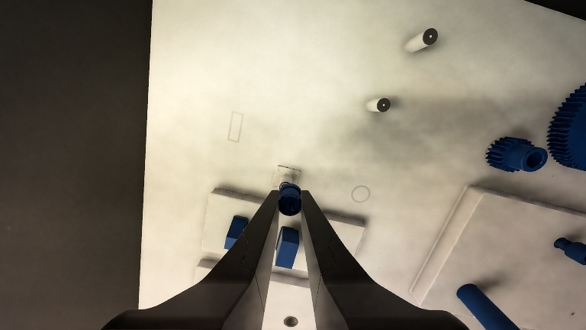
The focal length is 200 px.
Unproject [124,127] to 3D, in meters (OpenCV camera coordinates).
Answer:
(-0.119, -0.027, 0.143)

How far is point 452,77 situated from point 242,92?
13.5 cm

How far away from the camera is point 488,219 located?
142 mm

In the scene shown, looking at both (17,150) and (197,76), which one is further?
(17,150)

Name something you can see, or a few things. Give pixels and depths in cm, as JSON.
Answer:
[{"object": "small blue bolt", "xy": [580, 255], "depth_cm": 13.3}, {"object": "blue cylinder", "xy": [496, 322], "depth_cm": 13.2}, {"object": "small blue gear", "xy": [526, 156], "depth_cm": 12.2}]

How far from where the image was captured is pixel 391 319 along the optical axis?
0.147ft

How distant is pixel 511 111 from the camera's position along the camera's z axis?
5.28 inches

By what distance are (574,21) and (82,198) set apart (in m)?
0.353

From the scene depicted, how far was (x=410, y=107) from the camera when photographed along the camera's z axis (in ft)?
0.438

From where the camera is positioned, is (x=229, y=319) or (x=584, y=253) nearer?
(x=229, y=319)

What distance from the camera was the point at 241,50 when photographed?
0.406 ft

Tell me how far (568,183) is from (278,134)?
21.7 centimetres

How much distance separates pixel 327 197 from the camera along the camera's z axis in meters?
0.152

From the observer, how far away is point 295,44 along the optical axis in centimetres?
12.3

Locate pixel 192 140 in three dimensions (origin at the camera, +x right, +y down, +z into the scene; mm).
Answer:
(-69, -17, 140)

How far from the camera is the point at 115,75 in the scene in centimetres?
13.3

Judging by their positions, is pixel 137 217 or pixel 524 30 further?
pixel 137 217

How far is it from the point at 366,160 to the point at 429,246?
0.305ft
